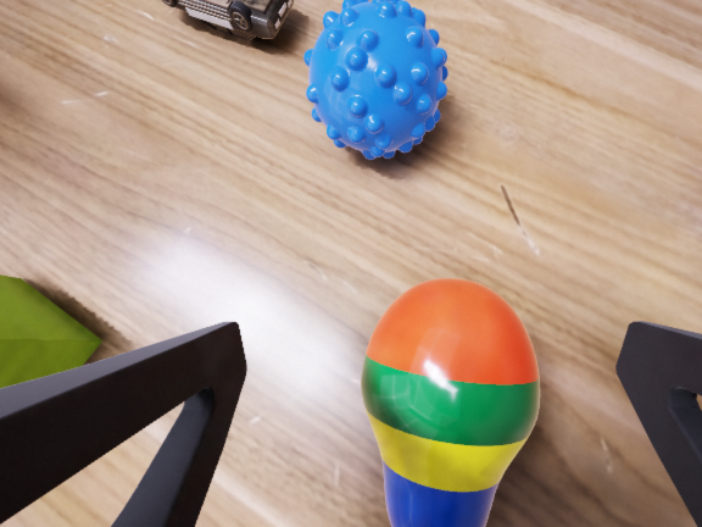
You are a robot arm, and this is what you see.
depth check: the maraca at (462,386) vs the point at (191,38), which is farther
=> point at (191,38)
Next: the point at (569,251) or the point at (466,334), which is closer to the camera?
=> point at (466,334)
Does the gap between the lens and the blue spiky ball at (377,68) exceed 190 mm? (yes/no)
=> No
